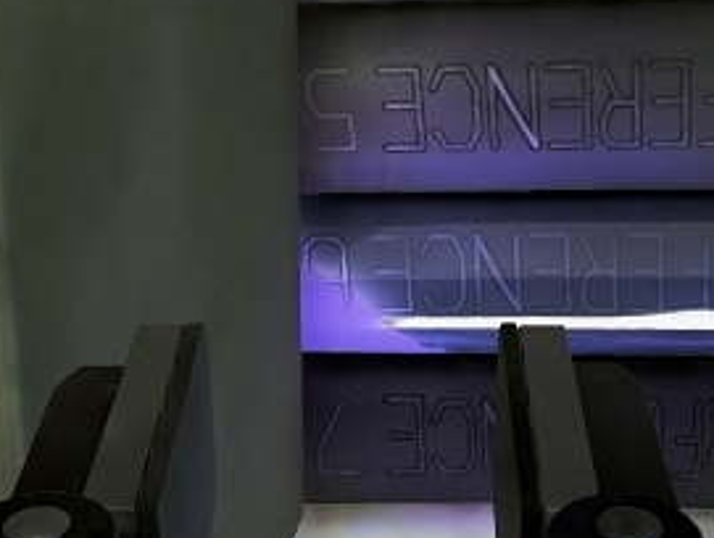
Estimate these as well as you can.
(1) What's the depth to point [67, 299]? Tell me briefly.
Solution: Point [67, 299] sits 21.0 cm from the camera.
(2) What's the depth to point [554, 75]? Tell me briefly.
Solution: Point [554, 75] sits 31.8 cm from the camera.
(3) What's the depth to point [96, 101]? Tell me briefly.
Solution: Point [96, 101] sits 21.2 cm from the camera.
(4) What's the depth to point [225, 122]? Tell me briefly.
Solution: Point [225, 122] sits 27.6 cm from the camera.
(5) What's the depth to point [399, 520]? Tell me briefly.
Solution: Point [399, 520] sits 38.3 cm from the camera.
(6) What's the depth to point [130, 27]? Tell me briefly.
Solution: Point [130, 27] sits 22.3 cm from the camera.
